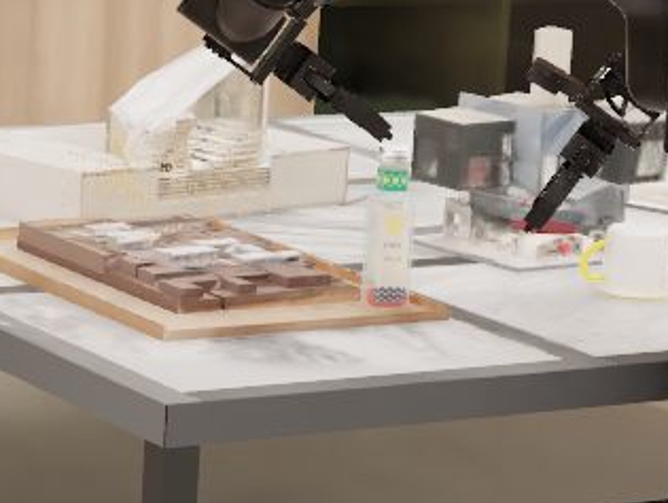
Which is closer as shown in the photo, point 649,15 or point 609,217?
point 649,15

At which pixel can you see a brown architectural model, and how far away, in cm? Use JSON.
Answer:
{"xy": [198, 253], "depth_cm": 438.0}

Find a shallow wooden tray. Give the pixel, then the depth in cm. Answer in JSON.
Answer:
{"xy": [1, 243], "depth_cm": 461.6}

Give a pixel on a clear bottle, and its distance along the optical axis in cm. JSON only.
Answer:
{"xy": [395, 228], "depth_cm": 430.9}

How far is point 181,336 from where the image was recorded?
13.471 ft

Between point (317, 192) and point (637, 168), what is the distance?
0.558 meters

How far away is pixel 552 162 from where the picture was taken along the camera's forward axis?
4752mm

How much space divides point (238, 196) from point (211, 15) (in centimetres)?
86.8

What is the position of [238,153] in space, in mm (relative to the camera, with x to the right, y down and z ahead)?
(-140, -143, 4949)

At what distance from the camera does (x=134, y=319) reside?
13.617ft

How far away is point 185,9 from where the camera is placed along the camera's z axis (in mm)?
4129

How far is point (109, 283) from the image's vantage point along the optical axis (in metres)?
4.368

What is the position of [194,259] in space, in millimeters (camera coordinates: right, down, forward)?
(-181, 11, 4378)

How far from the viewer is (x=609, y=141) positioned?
4434 mm

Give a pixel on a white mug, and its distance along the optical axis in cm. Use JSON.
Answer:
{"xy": [639, 276], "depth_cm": 452.4}

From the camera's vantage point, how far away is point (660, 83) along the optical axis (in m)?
4.100

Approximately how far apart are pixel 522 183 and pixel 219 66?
0.496m

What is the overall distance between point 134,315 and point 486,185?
786 millimetres

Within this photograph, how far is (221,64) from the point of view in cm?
494.5
